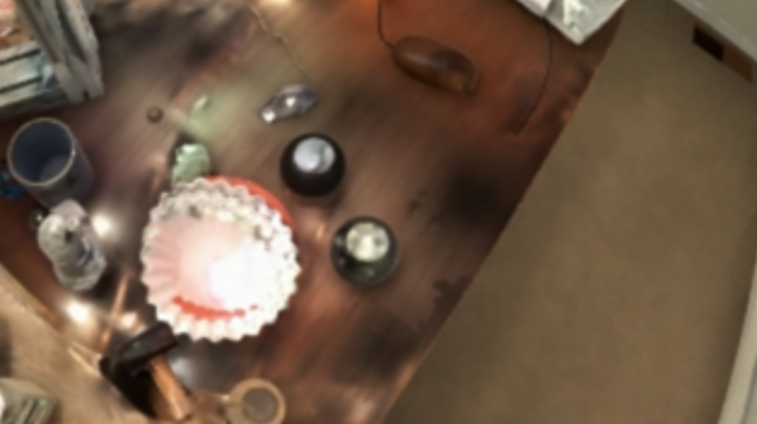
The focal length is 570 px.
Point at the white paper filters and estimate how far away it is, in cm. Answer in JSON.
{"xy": [206, 256], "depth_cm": 54.2}
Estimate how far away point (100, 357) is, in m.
0.50
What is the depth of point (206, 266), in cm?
53.9
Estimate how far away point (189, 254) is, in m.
0.54
